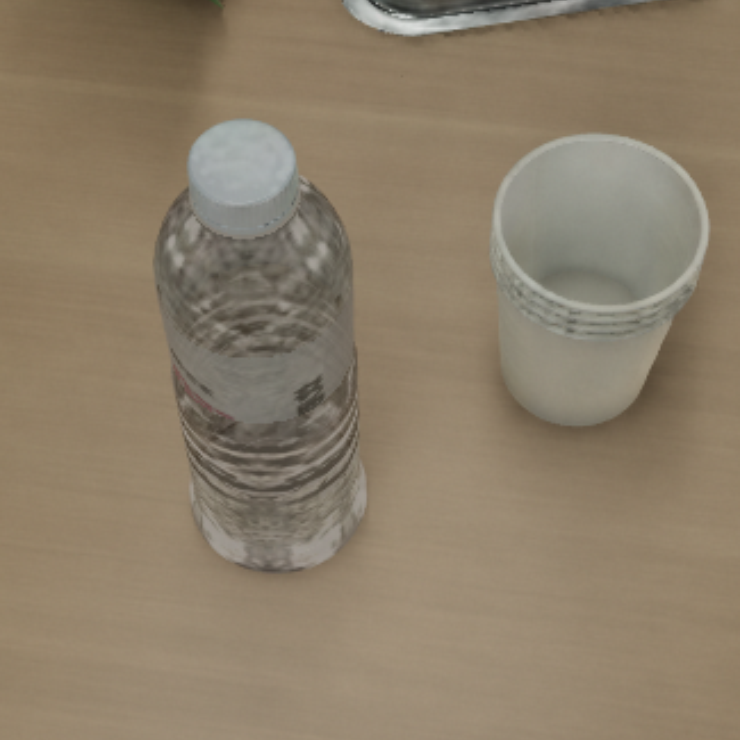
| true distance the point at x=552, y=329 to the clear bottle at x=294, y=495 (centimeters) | 10.5 |
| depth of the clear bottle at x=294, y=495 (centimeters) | 67.9 |
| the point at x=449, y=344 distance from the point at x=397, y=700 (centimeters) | 14.7 |
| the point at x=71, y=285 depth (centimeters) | 79.6 |
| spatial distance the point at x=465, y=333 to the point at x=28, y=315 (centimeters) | 17.3 |
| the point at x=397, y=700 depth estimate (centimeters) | 71.0 |
